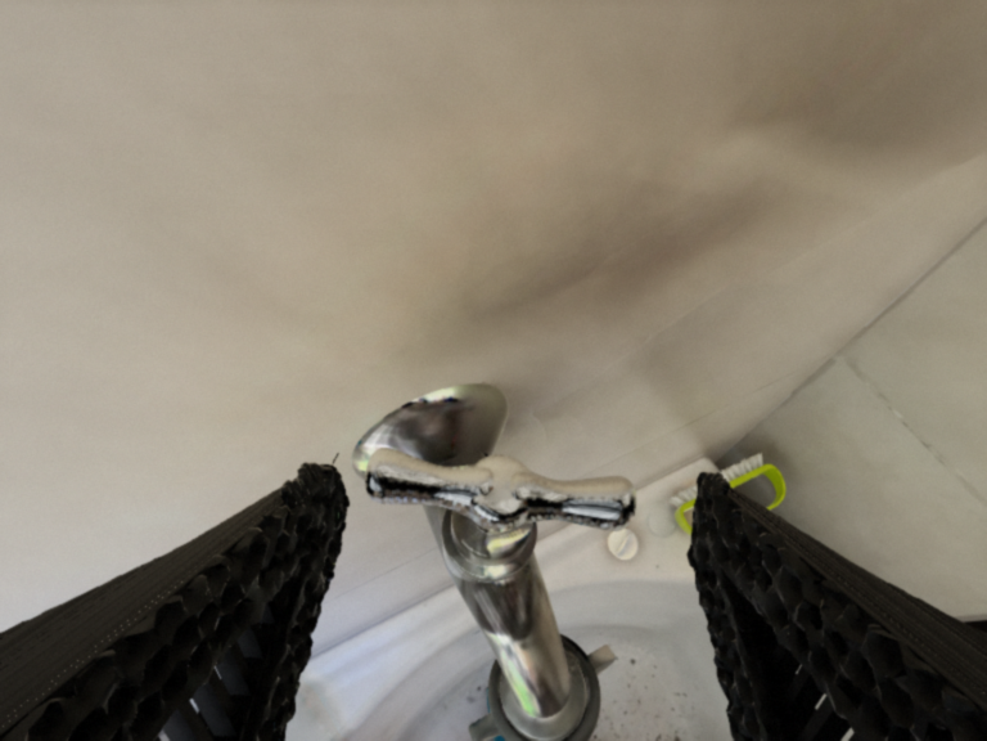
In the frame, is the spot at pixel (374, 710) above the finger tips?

No.

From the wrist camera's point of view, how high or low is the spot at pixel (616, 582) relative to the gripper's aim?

302 millimeters down.

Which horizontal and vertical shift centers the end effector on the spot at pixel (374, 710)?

102 millimeters to the left, 344 millimeters down.

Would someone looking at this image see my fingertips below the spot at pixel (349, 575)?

No.

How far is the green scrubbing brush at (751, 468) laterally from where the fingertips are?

217 millimeters to the right.

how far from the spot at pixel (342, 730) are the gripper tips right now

About 367 millimeters.

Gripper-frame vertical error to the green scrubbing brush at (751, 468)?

218 millimeters down.

